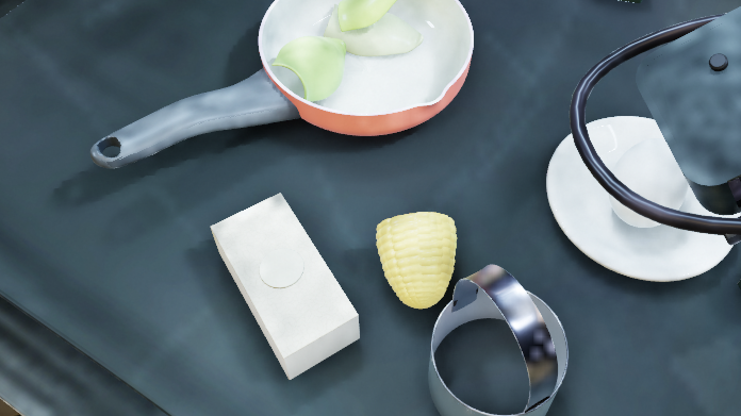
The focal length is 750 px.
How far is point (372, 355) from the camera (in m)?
0.326
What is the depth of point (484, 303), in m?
0.330
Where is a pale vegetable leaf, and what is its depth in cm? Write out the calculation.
Pixel: (402, 35)
Opposite edges: (326, 26), (422, 42)
Apparent span = √((422 - 326)² + (42 - 26)²) = 97 px
Real span ≈ 5.5 cm
Depth = focal length × real span / apparent span = 750 × 5.5 / 97 = 42.5 cm
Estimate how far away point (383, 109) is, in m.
0.410
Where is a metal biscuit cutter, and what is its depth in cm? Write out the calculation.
Pixel: (471, 295)
Opposite edges: (434, 326), (557, 390)
Apparent span = √((557 - 434)² + (390 - 326)²) = 139 px
Real span ≈ 5.8 cm
Depth = focal length × real span / apparent span = 750 × 5.8 / 139 = 31.3 cm
